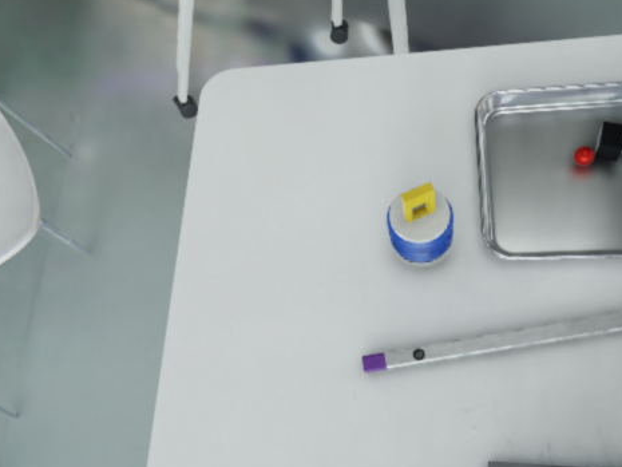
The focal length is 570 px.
How far does the camera sit from the black block at pixel (606,143)?
502 mm
What's the camera's distance to the metal tray at pixel (570,216)?
506 mm
How do the spot at (133,440) and the bellows at pixel (428,220) compare, which is closer to the camera?
the bellows at pixel (428,220)
